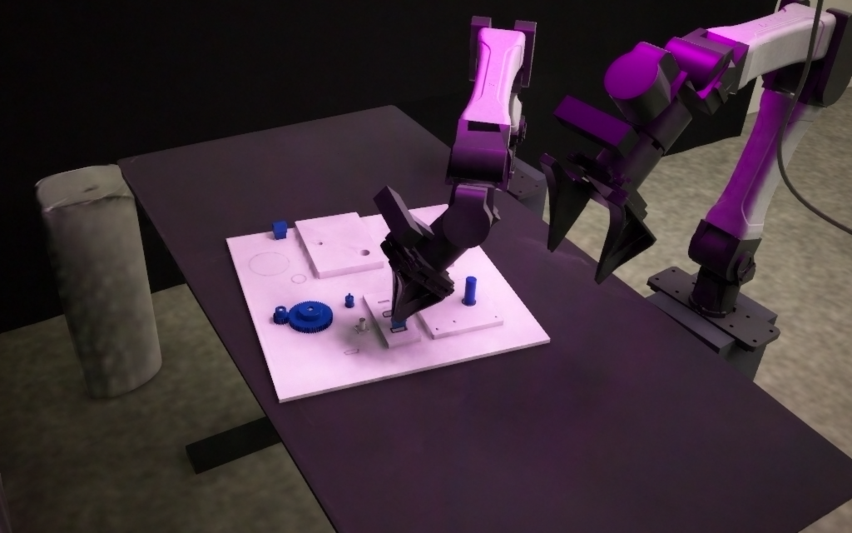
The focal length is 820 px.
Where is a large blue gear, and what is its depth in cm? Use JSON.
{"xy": [320, 316], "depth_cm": 114.7}
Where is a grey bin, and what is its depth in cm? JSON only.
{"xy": [94, 251], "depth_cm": 184.0}
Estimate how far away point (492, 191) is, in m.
1.001
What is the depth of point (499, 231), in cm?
138.5
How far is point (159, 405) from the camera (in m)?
2.062
